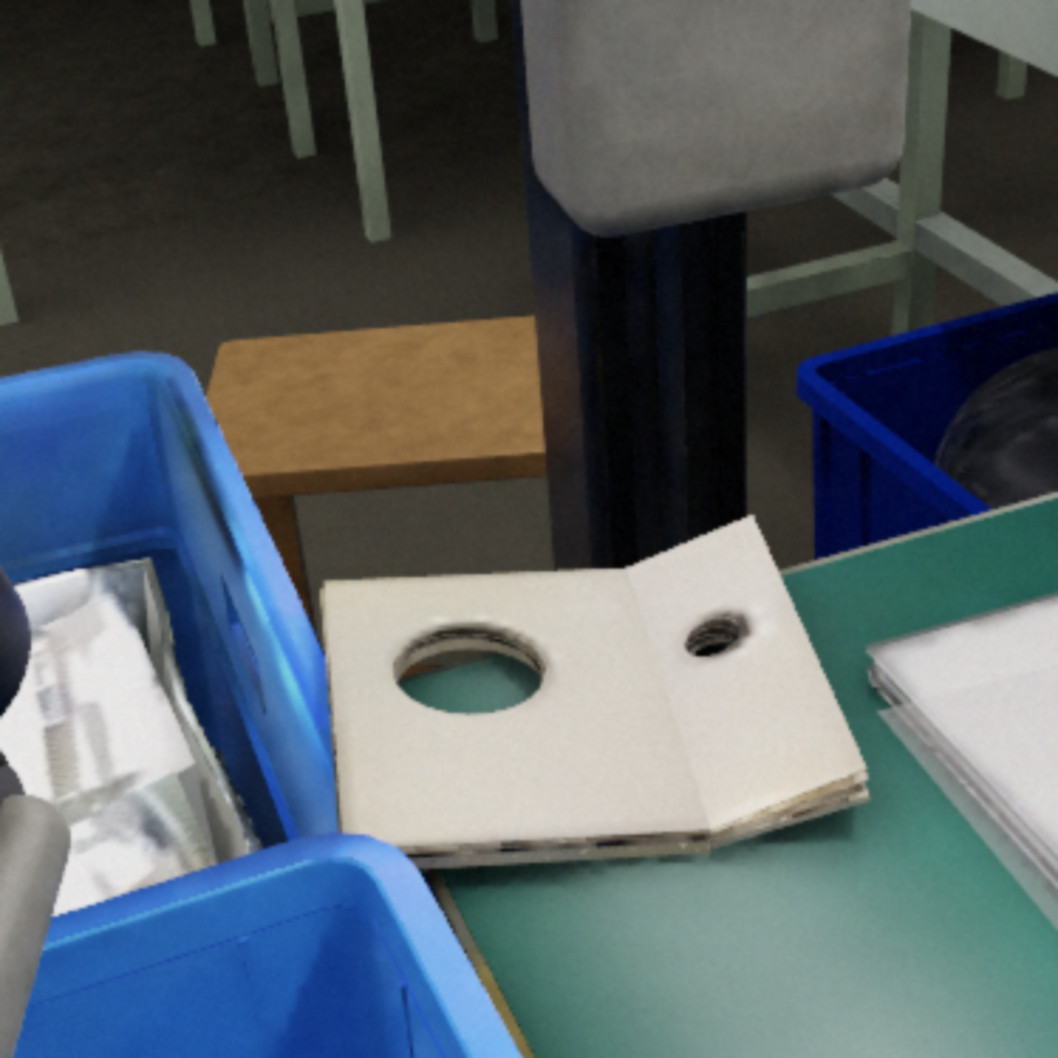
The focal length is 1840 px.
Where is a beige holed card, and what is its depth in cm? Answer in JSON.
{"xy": [400, 759], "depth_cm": 62.0}
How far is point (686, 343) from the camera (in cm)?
104.7
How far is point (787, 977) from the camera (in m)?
0.551
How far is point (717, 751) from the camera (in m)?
0.619
